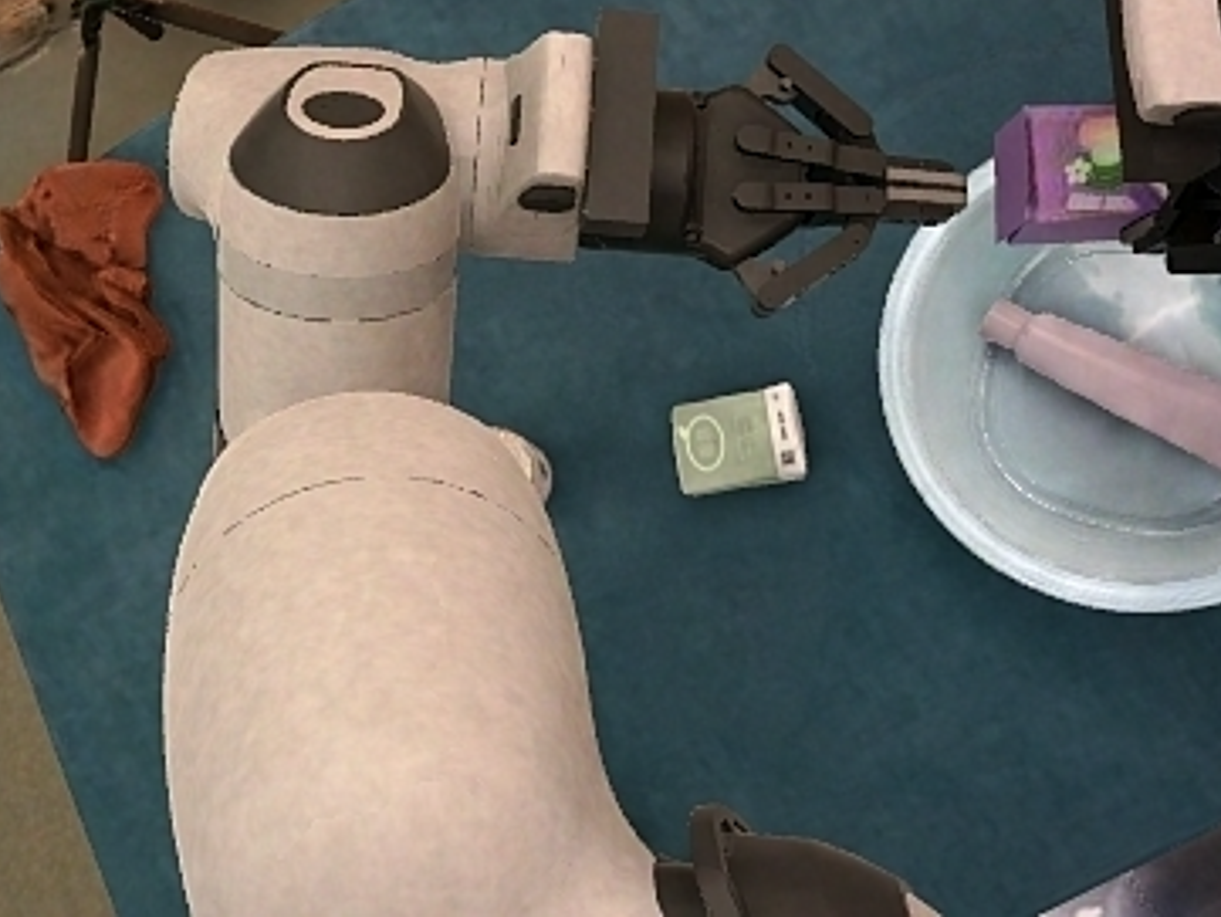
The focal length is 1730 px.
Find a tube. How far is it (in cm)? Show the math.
Position in the image: (1070, 356)
Endpoints: (1116, 415), (1148, 351)
Size in the image = √((1148 - 1116)² + (415 - 351)²) = 72 px
Real size ≈ 3.9 cm
Depth = focal length · real size / size in the image = 1730 · 3.9 / 72 = 93.7 cm
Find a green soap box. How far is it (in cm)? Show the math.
Position in the image: (715, 461)
Endpoints: (676, 450), (801, 429)
Size in the image = √((801 - 676)² + (450 - 429)²) = 127 px
Real size ≈ 7.4 cm
Depth = focal length · real size / size in the image = 1730 · 7.4 / 127 = 100.8 cm
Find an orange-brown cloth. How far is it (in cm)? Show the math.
Position in the image: (89, 353)
Endpoints: (71, 162), (90, 449)
Size in the image = √((90 - 71)² + (449 - 162)²) = 288 px
Real size ≈ 20.1 cm
Depth = focal length · real size / size in the image = 1730 · 20.1 / 288 = 120.7 cm
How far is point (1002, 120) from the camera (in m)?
1.022
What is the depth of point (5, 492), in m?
1.162
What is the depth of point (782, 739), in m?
0.983
